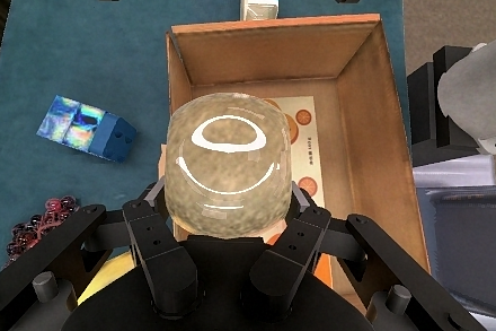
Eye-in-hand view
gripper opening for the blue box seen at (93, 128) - 2.4 inches
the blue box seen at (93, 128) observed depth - 11.5 inches
